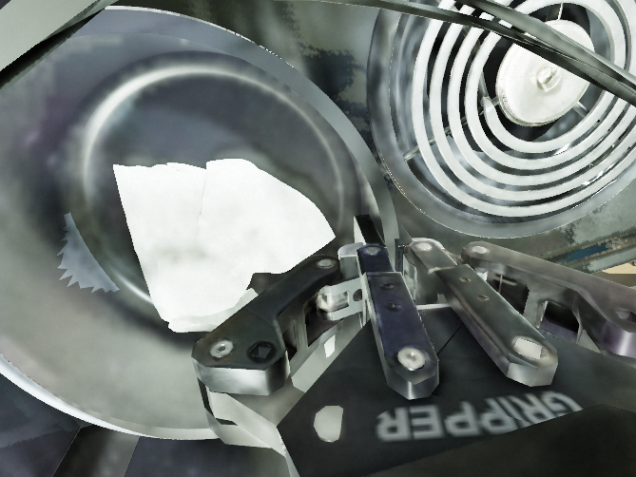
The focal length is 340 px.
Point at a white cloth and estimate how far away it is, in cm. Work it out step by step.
Position in the image: (245, 236)
Opposite edges: (138, 256), (307, 198)
Apparent span = sqrt((307 - 138)**2 + (256 - 198)**2) = 179 px
Actual span ~ 11.1 cm
Depth = focal length * actual span / apparent span = 340 * 11.1 / 179 = 21.1 cm
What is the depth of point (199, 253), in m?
0.208
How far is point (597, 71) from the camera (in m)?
0.099
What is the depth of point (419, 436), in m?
0.063
